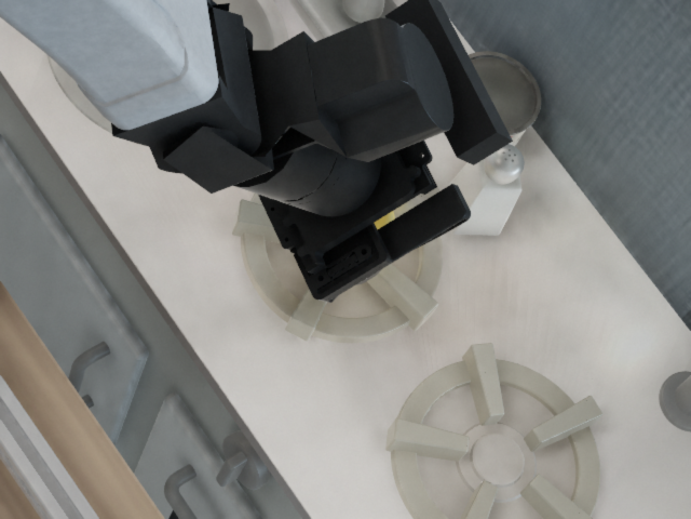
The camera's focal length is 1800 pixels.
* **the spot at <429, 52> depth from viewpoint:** 911mm
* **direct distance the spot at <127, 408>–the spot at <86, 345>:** 54mm
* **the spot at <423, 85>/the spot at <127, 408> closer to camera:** The spot at <423, 85>
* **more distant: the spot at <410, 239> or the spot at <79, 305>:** The spot at <79, 305>
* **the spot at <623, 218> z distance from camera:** 1179mm
